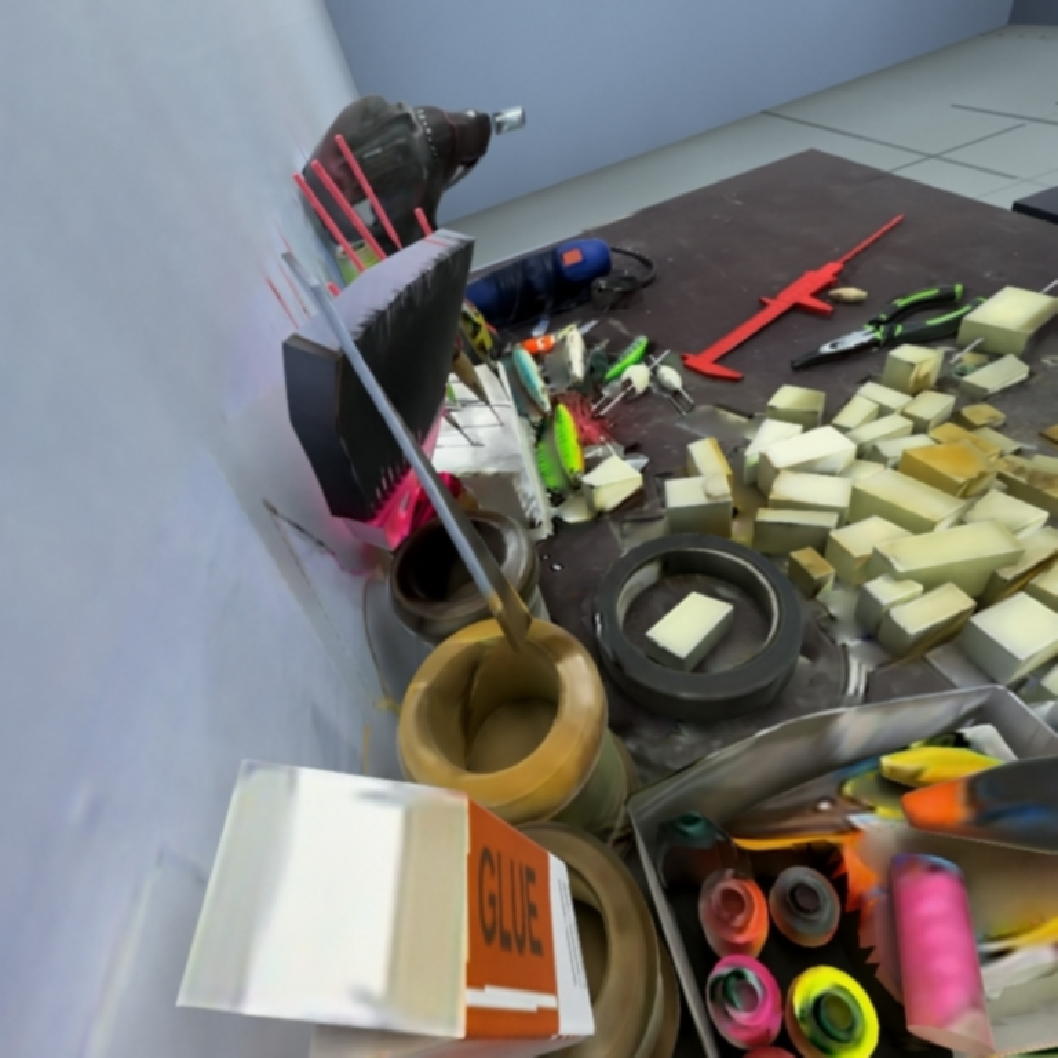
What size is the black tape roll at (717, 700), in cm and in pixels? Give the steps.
Real size ≈ 10.7 cm
Opposite edges: (594, 627), (803, 627)
Size in pixels = 803 - 594 = 209 px
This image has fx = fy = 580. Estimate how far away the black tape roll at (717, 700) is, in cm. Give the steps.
Distance = focal length × real size / size in pixels = 580 × 10.7 / 209 = 29.7 cm
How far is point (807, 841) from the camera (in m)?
0.23
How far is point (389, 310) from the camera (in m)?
0.23
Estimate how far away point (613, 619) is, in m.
0.32
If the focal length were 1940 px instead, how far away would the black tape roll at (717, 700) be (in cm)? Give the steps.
Distance = focal length × real size / size in pixels = 1940 × 10.7 / 209 = 99.3 cm
